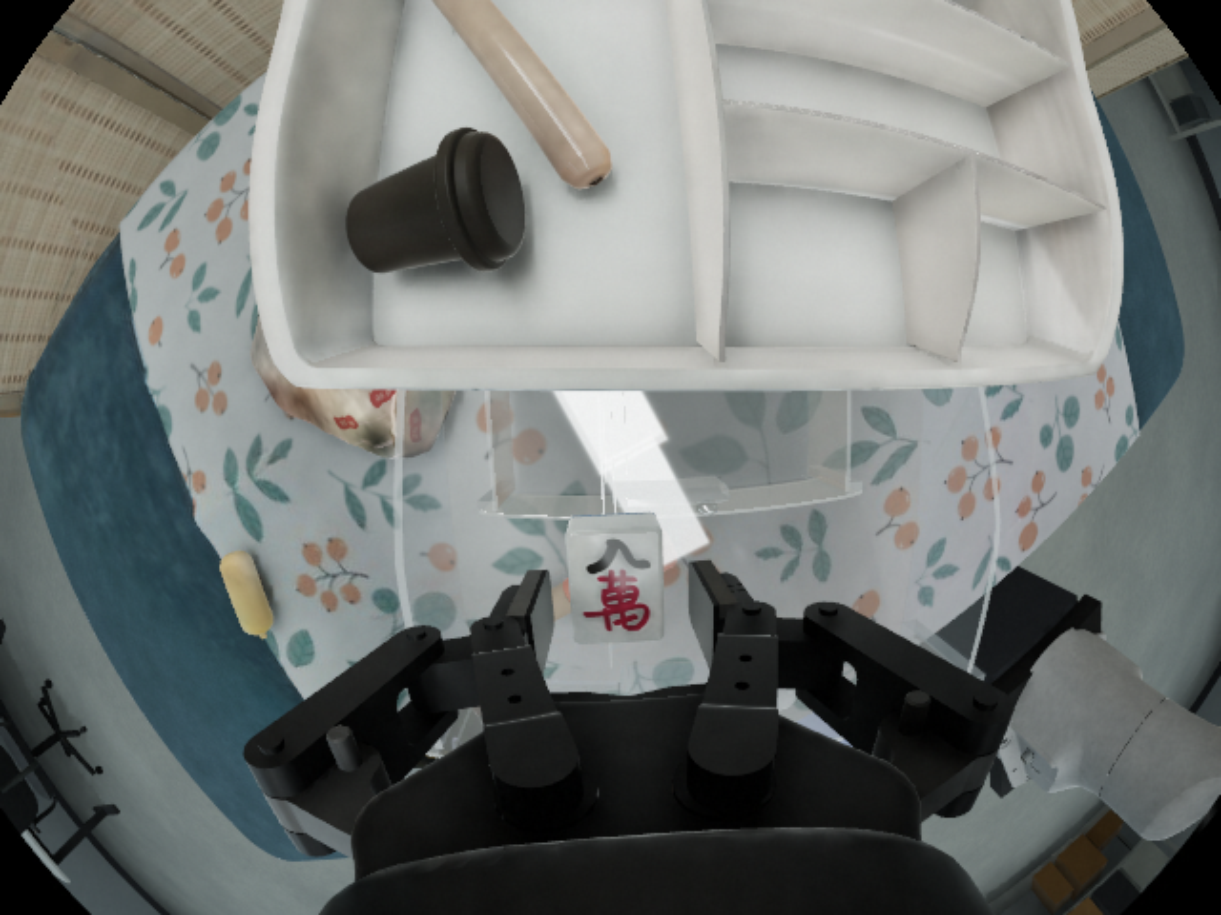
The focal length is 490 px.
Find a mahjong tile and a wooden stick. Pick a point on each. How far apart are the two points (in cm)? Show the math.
Mahjong tile: pixel (600, 549), depth ≈ 15.7 cm
Wooden stick: pixel (481, 18), depth ≈ 8.1 cm
Difference across the image ≈ 14.1 cm
Depth difference = 15.7 − 8.1 = 7.6 cm
Straight-line distance = √(difference across the image² + depth difference²) = √(14.1² + 7.6²) = 16.0 cm
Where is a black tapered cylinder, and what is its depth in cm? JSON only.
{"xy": [397, 214], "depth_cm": 7.9}
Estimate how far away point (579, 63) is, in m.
0.095
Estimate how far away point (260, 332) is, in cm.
26.4
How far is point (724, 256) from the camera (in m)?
0.076
